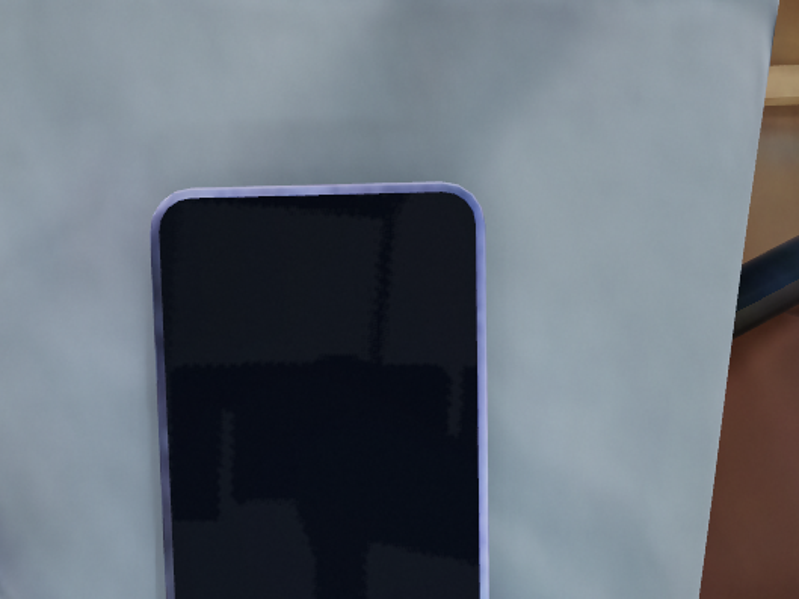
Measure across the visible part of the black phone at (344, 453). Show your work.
True size ≈ 7.6 cm
Endpoints: (160, 455), (487, 452)
Size in pixels = √((487 − 160)² + (455 − 452)²) = 327 px
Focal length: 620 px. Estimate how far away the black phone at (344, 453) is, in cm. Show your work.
Distance = focal length × true size / size in pixels = 620 × 7.6 / 327 = 14.4 cm
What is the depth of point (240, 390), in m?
0.144
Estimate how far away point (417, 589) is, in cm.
14.7
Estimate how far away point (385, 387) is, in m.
0.144
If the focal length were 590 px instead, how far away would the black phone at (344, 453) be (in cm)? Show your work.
Distance = focal length × true size / size in pixels = 590 × 7.6 / 327 = 13.7 cm
